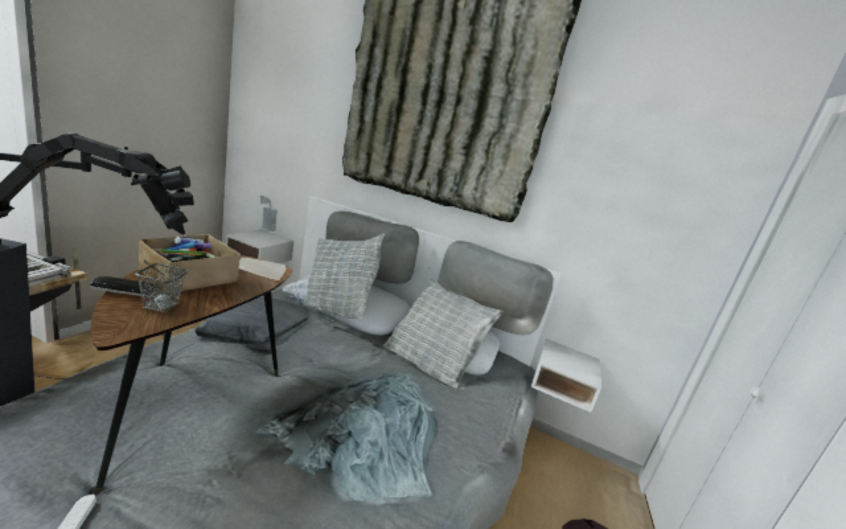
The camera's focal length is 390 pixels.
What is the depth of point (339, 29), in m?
2.376
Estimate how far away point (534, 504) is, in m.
1.874
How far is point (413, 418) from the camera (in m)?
1.507
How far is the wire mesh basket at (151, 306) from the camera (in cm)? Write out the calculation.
Actual size: about 13.7 cm
Opposite edges: (153, 310), (163, 264)
Size in the image = sqrt((163 - 153)^2 + (310 - 264)^2) = 47 px
Distance from the camera = focal length * actual size / size in the image = 390 * 13.7 / 47 = 113.7 cm
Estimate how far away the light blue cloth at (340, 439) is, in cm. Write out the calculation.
Actual size: about 55.8 cm
Opposite edges: (277, 439), (434, 439)
Size in the image = 434 - 277 = 157 px
Distance from the camera = focal length * actual size / size in the image = 390 * 55.8 / 157 = 138.6 cm
